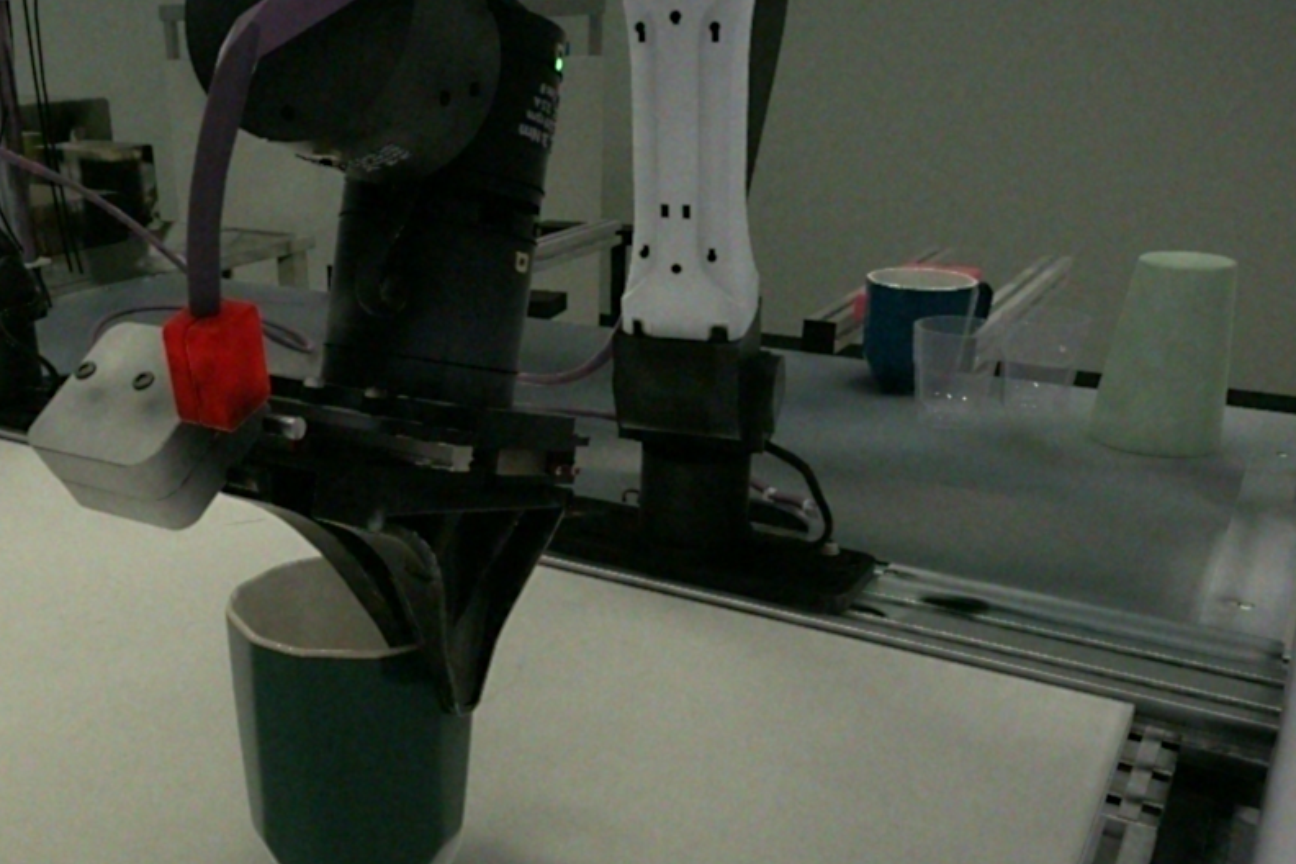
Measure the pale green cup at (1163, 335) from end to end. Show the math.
Real span: about 14.0 cm
Edges: (1152, 456), (1171, 252)
Span in pixels = sqrt((1171 - 1152)^2 + (456 - 252)^2) = 205 px
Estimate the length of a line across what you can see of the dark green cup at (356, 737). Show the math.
Real span: about 7.8 cm
Edges: (242, 752), (472, 722)
Span in pixels = sqrt((472 - 242)^2 + (752 - 722)^2) = 232 px
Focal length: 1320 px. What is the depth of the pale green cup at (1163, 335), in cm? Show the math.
Depth = focal length * real span / span in pixels = 1320 * 14.0 / 205 = 90.1 cm
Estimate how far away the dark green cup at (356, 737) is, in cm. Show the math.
Depth = focal length * real span / span in pixels = 1320 * 7.8 / 232 = 44.4 cm
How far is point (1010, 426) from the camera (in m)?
0.99
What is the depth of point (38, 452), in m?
0.31
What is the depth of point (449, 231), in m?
0.35
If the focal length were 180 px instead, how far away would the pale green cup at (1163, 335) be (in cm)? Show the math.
Depth = focal length * real span / span in pixels = 180 * 14.0 / 205 = 12.3 cm
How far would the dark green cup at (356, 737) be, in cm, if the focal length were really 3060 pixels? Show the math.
Depth = focal length * real span / span in pixels = 3060 * 7.8 / 232 = 102.9 cm
